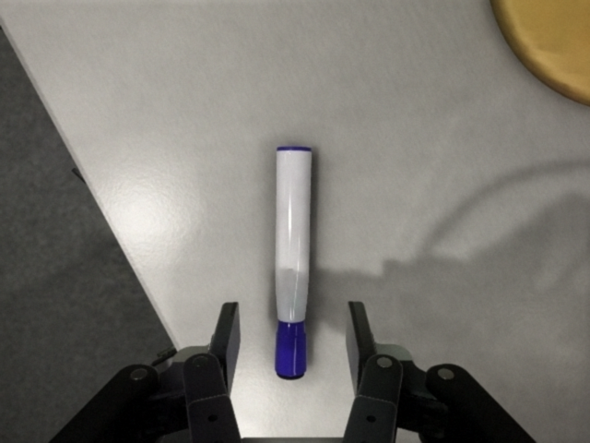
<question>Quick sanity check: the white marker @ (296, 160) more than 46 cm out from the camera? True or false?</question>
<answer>false</answer>
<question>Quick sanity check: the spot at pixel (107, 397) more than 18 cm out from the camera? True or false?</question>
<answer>false</answer>
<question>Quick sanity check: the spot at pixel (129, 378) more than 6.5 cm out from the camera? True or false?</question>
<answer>true</answer>
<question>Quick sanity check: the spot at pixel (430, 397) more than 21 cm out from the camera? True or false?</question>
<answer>false</answer>
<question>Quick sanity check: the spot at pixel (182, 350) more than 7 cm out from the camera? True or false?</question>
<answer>true</answer>
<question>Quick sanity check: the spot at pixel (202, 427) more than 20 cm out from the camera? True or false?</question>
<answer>false</answer>
